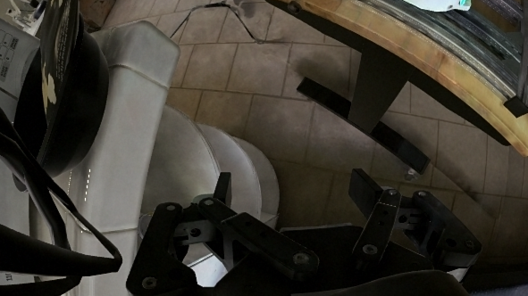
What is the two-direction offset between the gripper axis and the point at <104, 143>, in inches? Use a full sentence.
Lining up the fingers on the point at <104, 143> means moving them 6.1 inches left and 0.8 inches up.

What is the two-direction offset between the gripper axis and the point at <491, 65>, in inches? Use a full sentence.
Getting the TCP in line with the point at <491, 65> takes 12.8 inches right and 4.6 inches up.

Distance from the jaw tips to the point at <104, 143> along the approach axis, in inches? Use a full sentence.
In the gripper's forward direction, the gap from the tips to the point at <104, 143> measures 0.3 inches.

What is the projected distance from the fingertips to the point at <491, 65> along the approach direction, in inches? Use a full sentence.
The forward distance from the fingertips along the gripper's axis to the point at <491, 65> is 2.5 inches.

